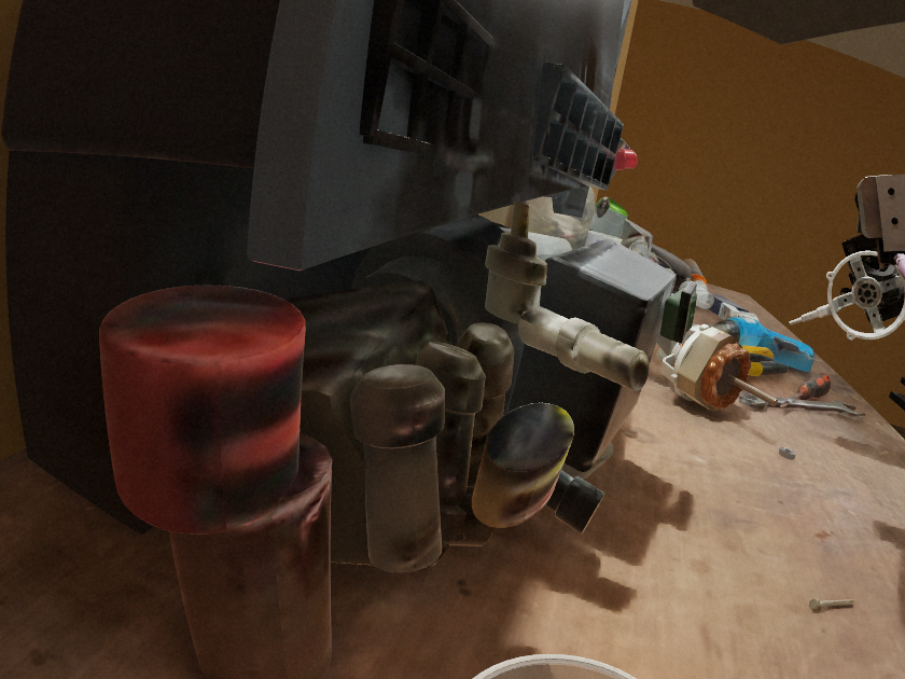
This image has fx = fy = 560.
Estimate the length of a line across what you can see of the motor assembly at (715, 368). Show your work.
Physical size: about 8.5 cm
Opposite edges: (712, 326), (719, 409)
Apparent size = sqrt((719 - 712)^2 + (409 - 326)^2) = 83 px
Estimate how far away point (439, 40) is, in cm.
15.3
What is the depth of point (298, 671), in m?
0.17
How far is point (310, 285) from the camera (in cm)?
33.4
